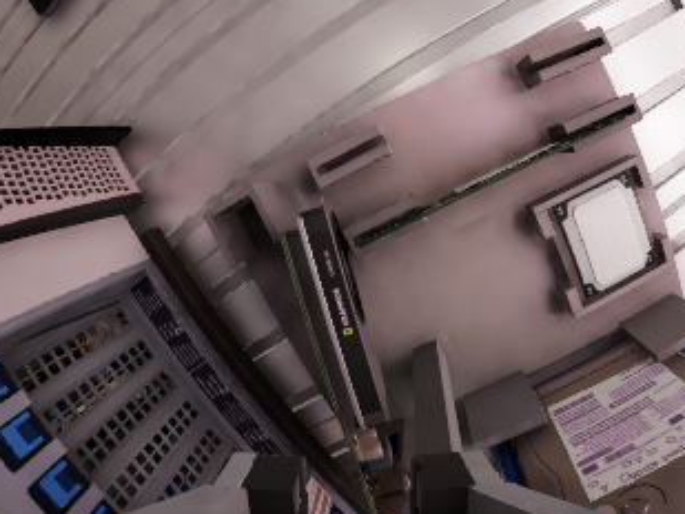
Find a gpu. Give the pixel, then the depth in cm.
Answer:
[326, 251], 14.8 cm

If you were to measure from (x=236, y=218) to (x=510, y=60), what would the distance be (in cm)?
15.6

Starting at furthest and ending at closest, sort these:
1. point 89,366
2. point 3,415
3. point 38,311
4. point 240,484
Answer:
point 89,366
point 38,311
point 3,415
point 240,484

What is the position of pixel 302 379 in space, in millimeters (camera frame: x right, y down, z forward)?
(-24, 71, 239)

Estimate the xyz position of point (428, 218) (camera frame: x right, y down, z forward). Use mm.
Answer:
(42, -19, 205)

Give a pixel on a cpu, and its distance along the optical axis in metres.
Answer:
(606,260), 0.182 metres

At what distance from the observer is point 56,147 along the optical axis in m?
0.175

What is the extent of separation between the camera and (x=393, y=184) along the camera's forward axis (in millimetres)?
204

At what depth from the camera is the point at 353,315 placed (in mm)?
149

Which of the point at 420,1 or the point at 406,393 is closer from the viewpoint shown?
the point at 420,1

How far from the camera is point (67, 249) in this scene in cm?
16.8

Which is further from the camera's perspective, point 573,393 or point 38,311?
point 573,393

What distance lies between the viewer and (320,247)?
148 millimetres

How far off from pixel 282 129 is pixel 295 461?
17.3cm

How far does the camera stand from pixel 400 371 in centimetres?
22.4

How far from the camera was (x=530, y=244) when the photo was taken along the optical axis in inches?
7.86

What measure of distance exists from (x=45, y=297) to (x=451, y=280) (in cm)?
18.8

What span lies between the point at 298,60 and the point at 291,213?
3.29 inches

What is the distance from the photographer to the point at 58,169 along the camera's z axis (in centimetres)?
17.1
